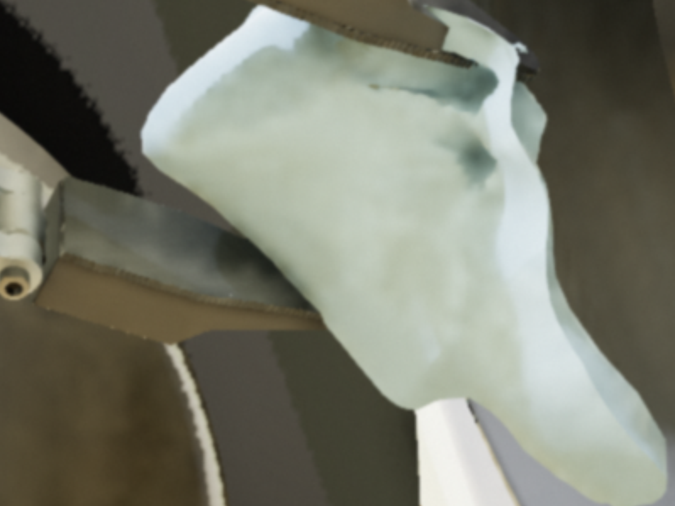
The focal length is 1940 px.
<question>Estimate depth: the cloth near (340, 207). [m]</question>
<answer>The depth is 0.324m.</answer>
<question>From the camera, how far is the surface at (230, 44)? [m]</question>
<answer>Maybe 0.327m.</answer>
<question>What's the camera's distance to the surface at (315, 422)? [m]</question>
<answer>0.648m from the camera.</answer>
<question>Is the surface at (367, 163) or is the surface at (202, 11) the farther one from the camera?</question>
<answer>The farther one is the surface at (202, 11).</answer>
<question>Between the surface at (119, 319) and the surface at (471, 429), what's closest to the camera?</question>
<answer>The surface at (119, 319) is closer to the camera.</answer>
